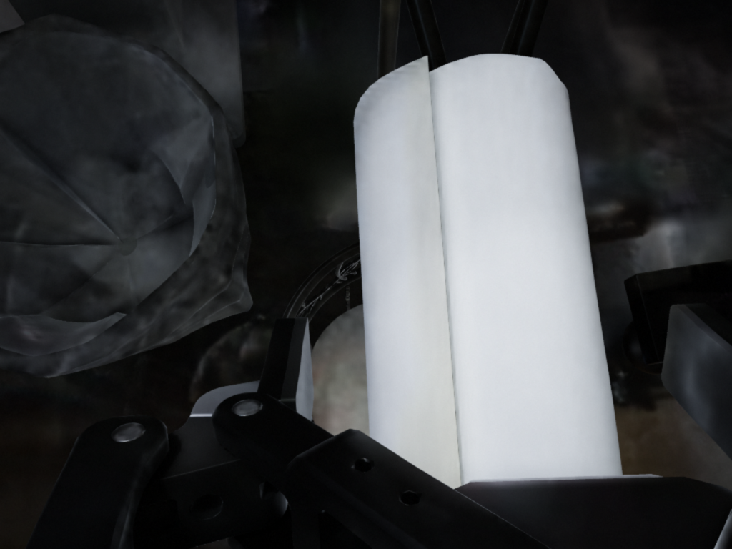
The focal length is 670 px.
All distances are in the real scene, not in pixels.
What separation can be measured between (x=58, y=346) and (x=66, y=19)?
26.2 centimetres

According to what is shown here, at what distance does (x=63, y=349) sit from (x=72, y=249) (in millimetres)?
160

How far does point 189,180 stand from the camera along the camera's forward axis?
1.966 ft

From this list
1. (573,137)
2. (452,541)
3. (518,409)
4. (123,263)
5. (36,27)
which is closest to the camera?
(452,541)

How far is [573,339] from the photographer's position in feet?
0.44

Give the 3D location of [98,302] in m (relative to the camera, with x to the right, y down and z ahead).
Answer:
(-0.250, 0.026, 0.629)

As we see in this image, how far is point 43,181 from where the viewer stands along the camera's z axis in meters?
0.60

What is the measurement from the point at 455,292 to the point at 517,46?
0.220 feet

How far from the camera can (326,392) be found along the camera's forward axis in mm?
478

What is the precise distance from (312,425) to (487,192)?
0.210 ft

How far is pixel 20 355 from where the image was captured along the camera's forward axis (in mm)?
479

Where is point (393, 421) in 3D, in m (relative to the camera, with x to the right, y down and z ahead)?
(0.006, 0.031, 0.142)

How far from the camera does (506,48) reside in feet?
0.69

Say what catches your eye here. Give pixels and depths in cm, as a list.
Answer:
- toilet paper stand (329, 289): 43.5 cm

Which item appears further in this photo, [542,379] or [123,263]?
[123,263]

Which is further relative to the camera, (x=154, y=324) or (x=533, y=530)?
(x=154, y=324)

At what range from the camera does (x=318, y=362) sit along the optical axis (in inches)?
19.05

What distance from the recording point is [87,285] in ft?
2.07
